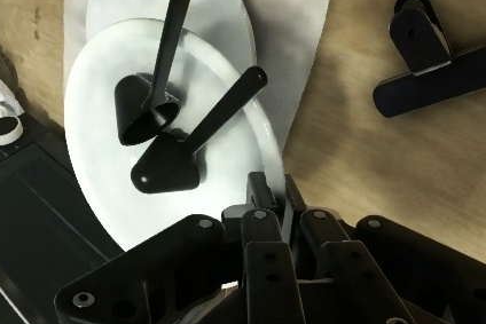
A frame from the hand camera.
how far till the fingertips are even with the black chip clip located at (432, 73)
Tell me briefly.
3.1cm forward.
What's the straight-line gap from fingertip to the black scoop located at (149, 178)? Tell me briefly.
roughly 5.9cm
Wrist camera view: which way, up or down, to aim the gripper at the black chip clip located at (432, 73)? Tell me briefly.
Go up to aim at the black chip clip located at (432, 73).
